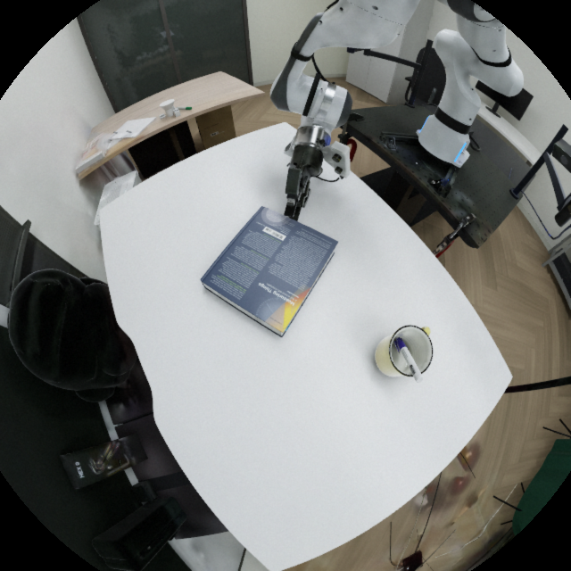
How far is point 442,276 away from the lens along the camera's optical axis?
1.721 feet

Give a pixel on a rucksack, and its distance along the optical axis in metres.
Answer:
[50,331], 0.314 metres

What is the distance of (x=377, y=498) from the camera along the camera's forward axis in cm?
32.3

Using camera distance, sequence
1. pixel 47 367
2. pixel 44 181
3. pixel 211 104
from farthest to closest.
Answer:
pixel 211 104
pixel 44 181
pixel 47 367

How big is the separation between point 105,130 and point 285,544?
7.297 ft

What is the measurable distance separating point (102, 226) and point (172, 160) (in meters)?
1.498

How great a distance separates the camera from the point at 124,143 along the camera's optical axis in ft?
3.034

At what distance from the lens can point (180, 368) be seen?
1.441 ft

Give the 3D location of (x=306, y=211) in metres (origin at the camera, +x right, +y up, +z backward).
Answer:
(0.055, 0.197, -0.598)

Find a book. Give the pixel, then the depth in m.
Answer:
(268, 292), 0.460 m

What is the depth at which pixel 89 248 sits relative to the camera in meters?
0.892

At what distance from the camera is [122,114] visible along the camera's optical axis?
1139 millimetres

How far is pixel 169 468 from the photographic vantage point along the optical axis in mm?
503

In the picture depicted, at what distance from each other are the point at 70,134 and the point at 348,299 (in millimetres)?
1803

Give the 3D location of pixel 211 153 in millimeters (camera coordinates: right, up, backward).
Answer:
(-265, 471, -714)

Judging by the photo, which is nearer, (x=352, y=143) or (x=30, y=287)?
(x=30, y=287)

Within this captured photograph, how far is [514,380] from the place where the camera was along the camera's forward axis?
3.286 feet

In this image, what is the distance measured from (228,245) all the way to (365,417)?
1.525 ft

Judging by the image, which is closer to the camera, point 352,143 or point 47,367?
point 47,367
